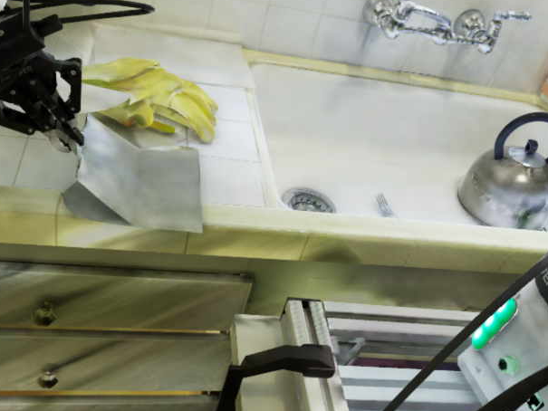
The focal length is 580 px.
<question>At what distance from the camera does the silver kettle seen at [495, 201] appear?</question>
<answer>About 116.6 cm.</answer>
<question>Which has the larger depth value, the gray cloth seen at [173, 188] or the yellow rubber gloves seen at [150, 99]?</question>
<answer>The yellow rubber gloves.</answer>
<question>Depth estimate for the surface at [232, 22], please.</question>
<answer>About 115.1 cm.</answer>
